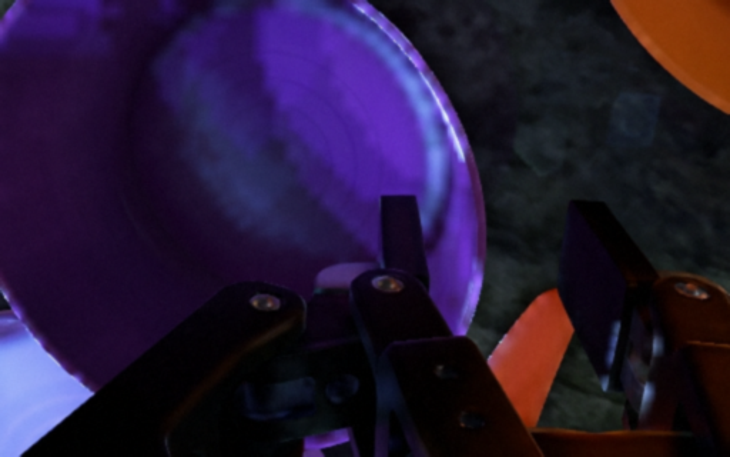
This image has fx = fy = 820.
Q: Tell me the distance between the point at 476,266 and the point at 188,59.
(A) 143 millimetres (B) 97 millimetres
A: (B) 97 millimetres
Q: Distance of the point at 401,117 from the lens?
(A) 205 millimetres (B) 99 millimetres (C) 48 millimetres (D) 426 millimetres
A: (A) 205 millimetres
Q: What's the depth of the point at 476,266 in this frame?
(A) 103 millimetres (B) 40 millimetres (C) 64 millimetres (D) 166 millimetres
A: (D) 166 millimetres
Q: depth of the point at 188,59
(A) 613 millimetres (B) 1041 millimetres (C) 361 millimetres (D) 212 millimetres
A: (D) 212 millimetres
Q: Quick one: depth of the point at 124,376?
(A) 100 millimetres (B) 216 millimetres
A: (A) 100 millimetres
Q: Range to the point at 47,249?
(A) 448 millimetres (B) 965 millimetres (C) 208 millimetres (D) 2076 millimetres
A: (C) 208 millimetres
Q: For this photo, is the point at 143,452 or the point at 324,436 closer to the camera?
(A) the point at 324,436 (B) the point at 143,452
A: (B) the point at 143,452
